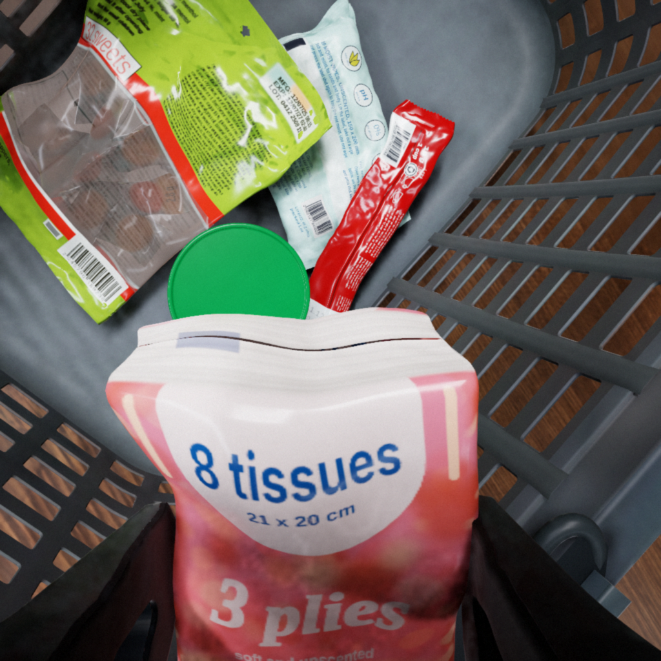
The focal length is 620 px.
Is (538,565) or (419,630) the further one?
(419,630)

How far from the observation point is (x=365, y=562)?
3.46 inches

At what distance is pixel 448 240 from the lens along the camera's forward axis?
34.0 cm

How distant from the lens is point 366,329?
91 millimetres

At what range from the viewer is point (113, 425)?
365mm

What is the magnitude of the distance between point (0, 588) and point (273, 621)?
17.4 cm

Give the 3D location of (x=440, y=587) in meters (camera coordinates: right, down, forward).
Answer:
(0.016, 0.038, 0.091)

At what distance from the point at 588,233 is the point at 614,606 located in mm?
142

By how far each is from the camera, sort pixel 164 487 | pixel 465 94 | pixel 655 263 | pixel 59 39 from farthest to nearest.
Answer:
pixel 164 487 → pixel 465 94 → pixel 59 39 → pixel 655 263

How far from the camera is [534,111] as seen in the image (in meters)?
0.368

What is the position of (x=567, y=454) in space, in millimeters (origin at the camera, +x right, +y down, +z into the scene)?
(63, 33, 164)

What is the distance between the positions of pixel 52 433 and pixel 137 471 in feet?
0.173

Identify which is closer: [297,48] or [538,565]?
[538,565]

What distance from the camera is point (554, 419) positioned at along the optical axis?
1.437 feet

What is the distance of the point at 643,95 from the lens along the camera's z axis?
272mm

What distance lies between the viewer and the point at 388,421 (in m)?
0.079

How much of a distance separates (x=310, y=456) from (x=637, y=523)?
0.105m
